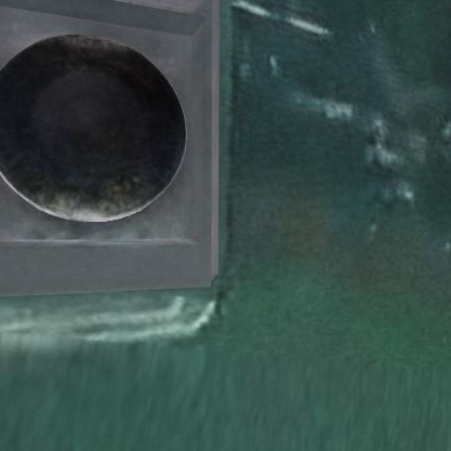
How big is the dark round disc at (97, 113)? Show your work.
Physical size ≈ 4.4 cm
Edge pixels: (18, 193), (150, 61)
Apparent size = √((150 − 18)² + (193 − 61)²) = 187 px
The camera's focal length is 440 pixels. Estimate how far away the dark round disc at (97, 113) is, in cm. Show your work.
Depth = focal length × physical size ÷ apparent size = 440 × 4.4 ÷ 187 = 10.4 cm
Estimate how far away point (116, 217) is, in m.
0.110
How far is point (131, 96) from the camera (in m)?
0.108
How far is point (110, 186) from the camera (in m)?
0.107
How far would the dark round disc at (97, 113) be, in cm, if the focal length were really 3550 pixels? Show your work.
Depth = focal length × physical size ÷ apparent size = 3550 × 4.4 ÷ 187 = 83.5 cm
